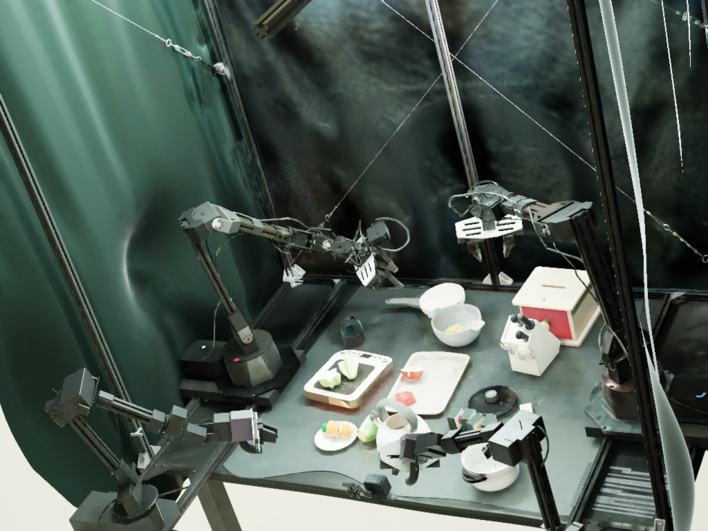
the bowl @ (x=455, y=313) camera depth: 10.4ft
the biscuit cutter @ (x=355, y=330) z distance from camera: 10.7ft
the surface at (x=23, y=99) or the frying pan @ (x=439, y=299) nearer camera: The surface at (x=23, y=99)
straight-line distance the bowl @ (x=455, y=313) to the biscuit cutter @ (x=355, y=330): 0.8ft
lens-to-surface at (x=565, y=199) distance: 10.0ft
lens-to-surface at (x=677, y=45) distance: 8.9ft
